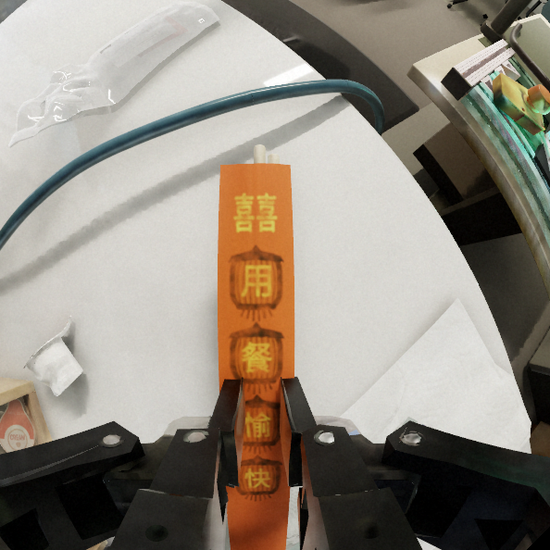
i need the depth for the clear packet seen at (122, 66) 13.0 cm
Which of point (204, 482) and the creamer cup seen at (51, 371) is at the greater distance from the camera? The creamer cup seen at (51, 371)
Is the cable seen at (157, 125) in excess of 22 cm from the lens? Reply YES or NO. NO
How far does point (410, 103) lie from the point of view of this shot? 105.8 cm
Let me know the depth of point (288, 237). 9.8 cm
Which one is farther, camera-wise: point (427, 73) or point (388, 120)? Point (388, 120)
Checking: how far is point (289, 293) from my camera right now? 9.6 cm
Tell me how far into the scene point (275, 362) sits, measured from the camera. 9.4 cm
